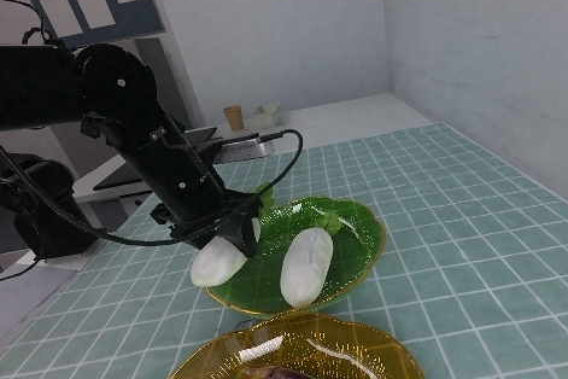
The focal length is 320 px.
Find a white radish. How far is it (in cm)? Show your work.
Location: (218, 268)
Endpoints: (195, 284), (233, 246)
Size in pixels = √((233 − 195)² + (284 − 246)²) = 54 px
Physical size ≈ 5.9 cm
Depth = focal length × physical size ÷ size in pixels = 320 × 5.9 ÷ 54 = 35.0 cm
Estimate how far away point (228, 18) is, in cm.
133.5
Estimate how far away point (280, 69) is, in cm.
144.2
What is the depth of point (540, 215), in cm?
45.5
